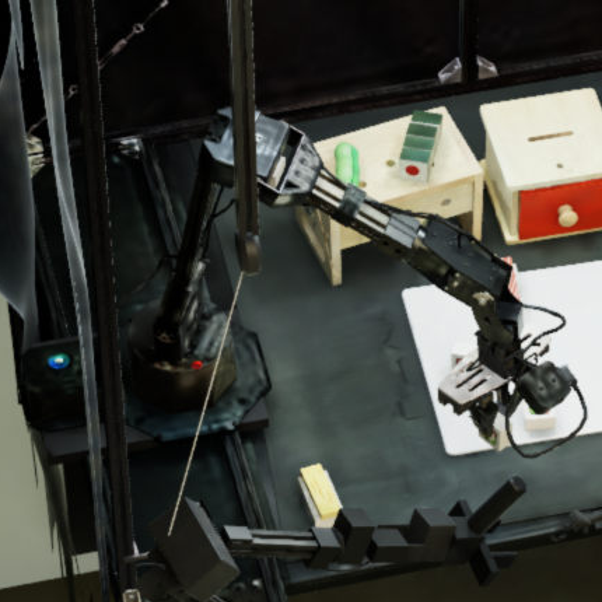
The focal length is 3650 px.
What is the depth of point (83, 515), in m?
5.183
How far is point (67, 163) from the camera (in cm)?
381.4
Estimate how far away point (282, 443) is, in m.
4.398
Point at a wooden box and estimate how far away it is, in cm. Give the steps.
Pixel: (534, 195)
Edges: (539, 95), (562, 236)
Span in pixels = √((562 - 539)² + (236 - 95)²) = 143 px
Real span ≈ 18.4 cm
Depth = focal length × real span / span in pixels = 3650 × 18.4 / 143 = 469.7 cm
